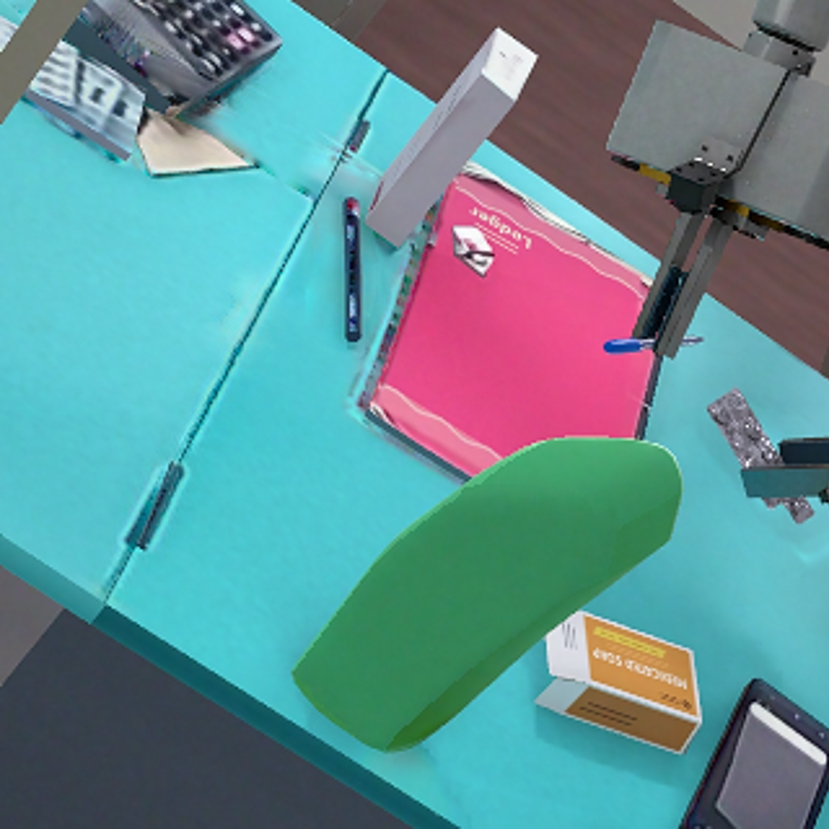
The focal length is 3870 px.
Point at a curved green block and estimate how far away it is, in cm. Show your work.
Location: (584, 519)
Opposite edges: (321, 712), (648, 443)
Size in pixels = sqrt((648 - 321)^2 + (712 - 443)^2) = 423 px
Real size: about 25.1 cm
Depth = focal length * real size / size in pixels = 3870 * 25.1 / 423 = 229.6 cm
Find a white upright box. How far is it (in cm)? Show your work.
Location: (418, 161)
Opposite edges: (375, 232), (522, 44)
Size in pixels = sqrt((522 - 375)^2 + (232 - 44)^2) = 239 px
Real size: about 16.1 cm
Depth = focal length * real size / size in pixels = 3870 * 16.1 / 239 = 260.7 cm
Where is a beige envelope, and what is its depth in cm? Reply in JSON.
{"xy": [159, 143], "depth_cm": 248.4}
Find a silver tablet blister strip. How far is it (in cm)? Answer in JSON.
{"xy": [737, 418], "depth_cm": 248.4}
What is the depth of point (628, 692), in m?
2.36
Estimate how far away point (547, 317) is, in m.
2.60
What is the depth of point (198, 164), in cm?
249.4
